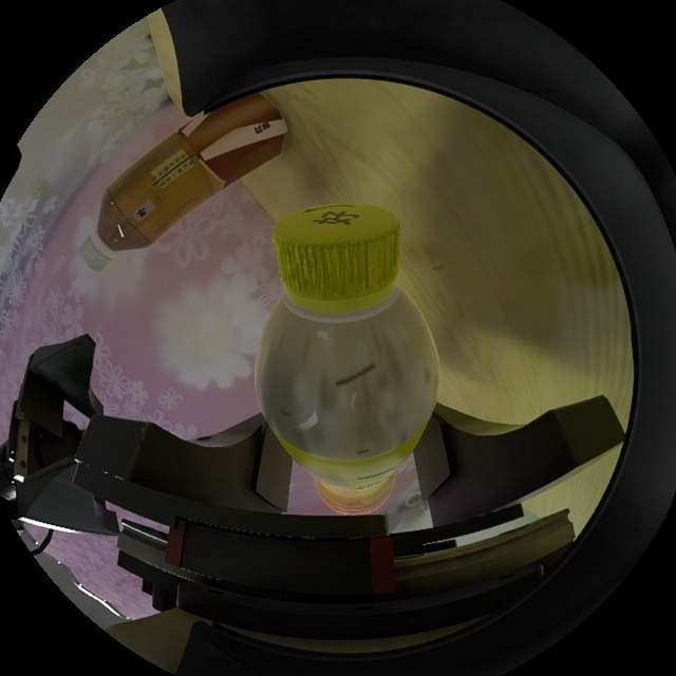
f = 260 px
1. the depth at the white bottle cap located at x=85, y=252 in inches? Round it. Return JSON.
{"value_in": 5}
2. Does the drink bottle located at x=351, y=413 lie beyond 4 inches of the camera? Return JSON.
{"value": false}
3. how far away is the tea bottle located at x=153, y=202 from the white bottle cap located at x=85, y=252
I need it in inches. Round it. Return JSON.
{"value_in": 3}
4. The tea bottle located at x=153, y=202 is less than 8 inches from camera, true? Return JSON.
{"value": true}
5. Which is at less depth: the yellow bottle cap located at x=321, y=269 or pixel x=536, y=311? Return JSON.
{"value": "yellow bottle cap located at x=321, y=269"}
